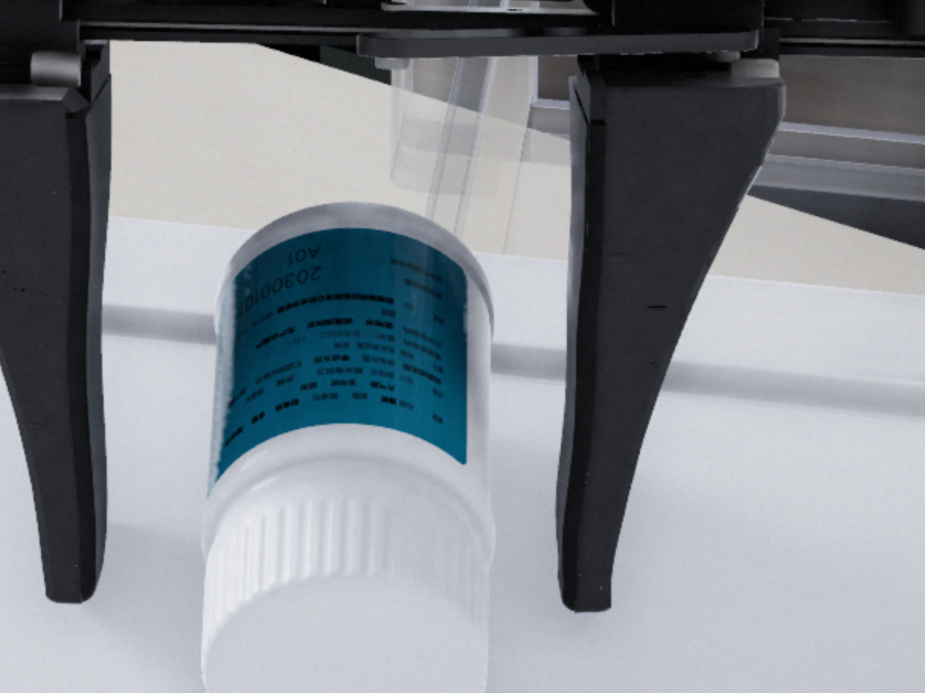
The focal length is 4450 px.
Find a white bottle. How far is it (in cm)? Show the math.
Location: (403, 334)
Opposite edges: (215, 381), (490, 388)
Size in pixels = sqrt((490 - 215)^2 + (388 - 381)^2) = 275 px
Actual size ≈ 3.6 cm
Distance = focal length * actual size / size in pixels = 4450 * 3.6 / 275 = 58.3 cm
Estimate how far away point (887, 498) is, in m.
0.601
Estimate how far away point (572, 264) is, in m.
0.585
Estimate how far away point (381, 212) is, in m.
0.588
